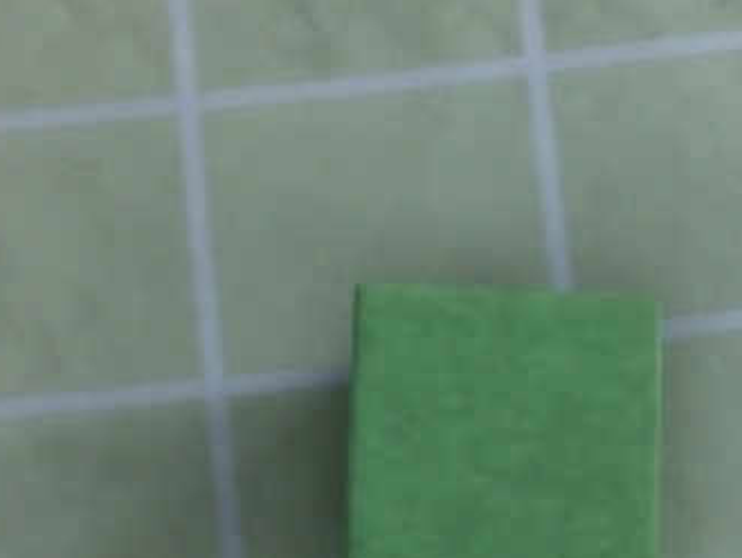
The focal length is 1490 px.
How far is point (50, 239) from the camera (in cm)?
19.7
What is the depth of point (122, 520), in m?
0.193
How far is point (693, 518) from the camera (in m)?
0.195
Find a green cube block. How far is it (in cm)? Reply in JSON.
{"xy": [558, 460], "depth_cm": 16.1}
